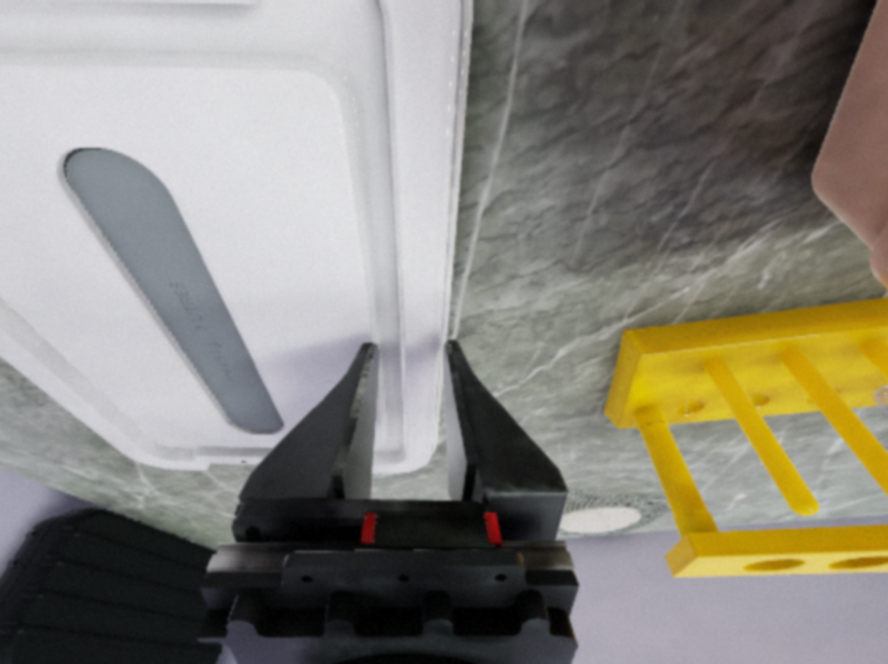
Query: Find the gripper displacement, left-right and up-down in the camera view, that aligns it with pixel (194, 336).
A) right 9.9 centimeters and up 0.8 centimeters
B) left 9.9 centimeters and up 0.8 centimeters
Result: B) left 9.9 centimeters and up 0.8 centimeters
Query: Pixel (174, 388): offset from the fingertips, in the hand frame?
A) left 12.5 centimeters, down 2.9 centimeters and forward 2.3 centimeters
B) left 12.5 centimeters, up 2.9 centimeters and forward 2.3 centimeters
C) right 12.5 centimeters, down 2.9 centimeters and forward 2.3 centimeters
D) right 12.5 centimeters, up 2.9 centimeters and forward 2.3 centimeters
Result: A) left 12.5 centimeters, down 2.9 centimeters and forward 2.3 centimeters
Query: By how much, and which way, is the yellow test tube rack @ (783, 353) off to the side of the gripper?
A) right 17.1 centimeters
B) left 17.1 centimeters
Result: A) right 17.1 centimeters
Query: Give the along-axis distance from the fingertip plane to the yellow test tube rack @ (783, 353).
A) 1.1 centimeters
B) 2.4 centimeters
Result: A) 1.1 centimeters
